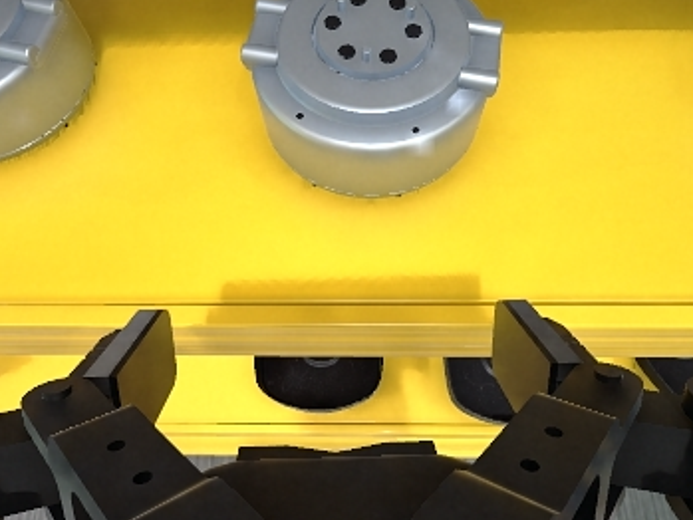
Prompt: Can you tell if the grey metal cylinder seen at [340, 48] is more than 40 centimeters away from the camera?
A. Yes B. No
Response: B

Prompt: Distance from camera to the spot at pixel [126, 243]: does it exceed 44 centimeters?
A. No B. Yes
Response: A

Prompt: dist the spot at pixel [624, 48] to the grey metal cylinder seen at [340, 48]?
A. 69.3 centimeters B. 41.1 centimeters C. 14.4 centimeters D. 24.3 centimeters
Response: C

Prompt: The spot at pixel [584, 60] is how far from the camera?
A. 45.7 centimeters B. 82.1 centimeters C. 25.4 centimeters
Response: C

